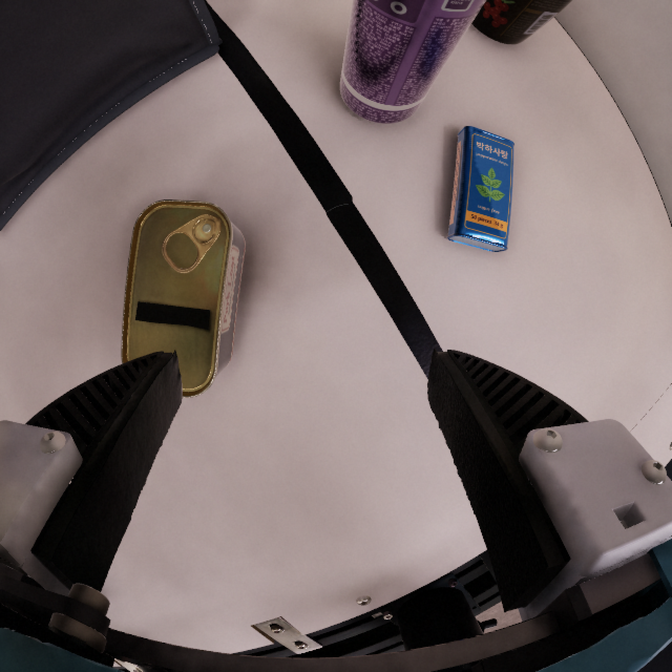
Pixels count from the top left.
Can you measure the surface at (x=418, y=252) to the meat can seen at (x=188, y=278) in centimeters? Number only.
13.9
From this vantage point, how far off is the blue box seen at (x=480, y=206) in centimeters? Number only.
19.1
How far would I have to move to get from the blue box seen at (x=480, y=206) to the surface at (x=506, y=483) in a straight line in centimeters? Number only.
17.7
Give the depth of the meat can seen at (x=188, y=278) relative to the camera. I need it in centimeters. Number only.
16.0
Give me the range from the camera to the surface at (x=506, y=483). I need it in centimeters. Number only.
6.4
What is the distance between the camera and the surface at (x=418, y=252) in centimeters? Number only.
21.4
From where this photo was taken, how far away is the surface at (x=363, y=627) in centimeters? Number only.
26.1
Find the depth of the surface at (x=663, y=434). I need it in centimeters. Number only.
25.5
